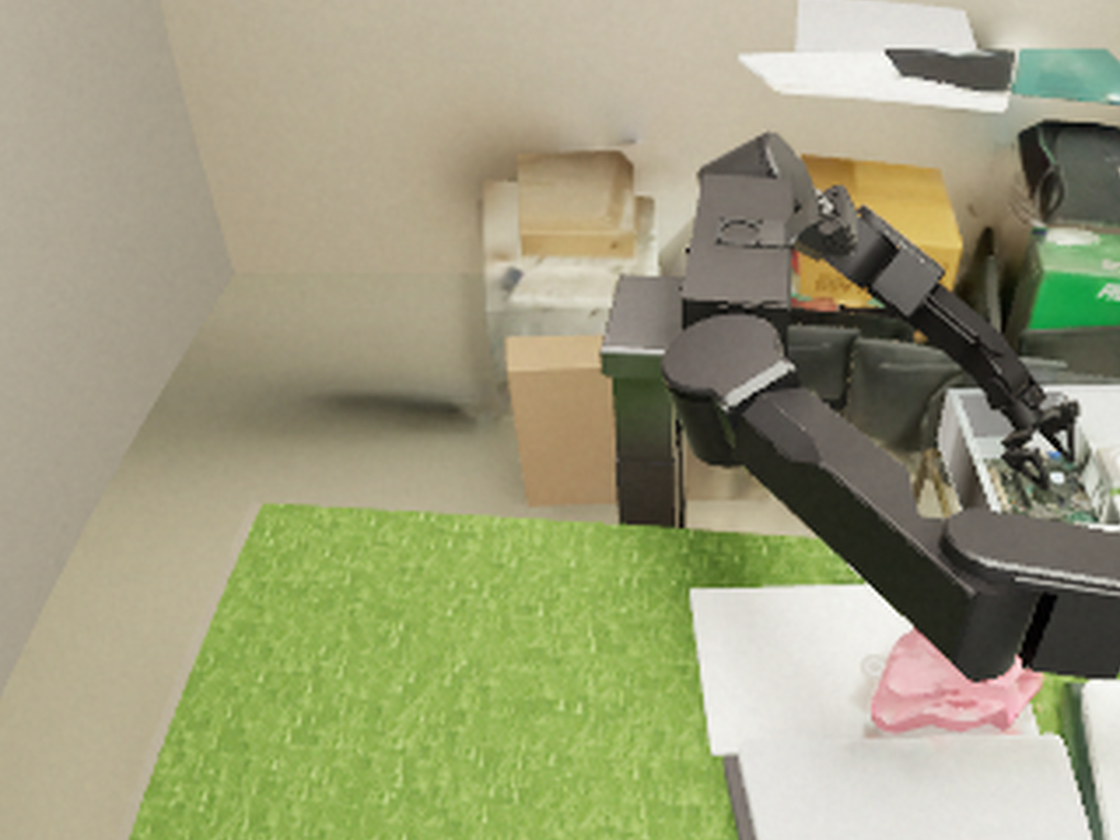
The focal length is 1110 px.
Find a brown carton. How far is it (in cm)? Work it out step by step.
Pixel: (565, 197)
Edges: (518, 208), (632, 208)
Span in the image = 632 - 518 = 114 px
True span ≈ 26.1 cm
Distance = focal length × true span / span in the image = 1110 × 26.1 / 114 = 254.1 cm
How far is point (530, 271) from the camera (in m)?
2.393
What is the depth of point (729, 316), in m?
1.086
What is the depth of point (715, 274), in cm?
112.5
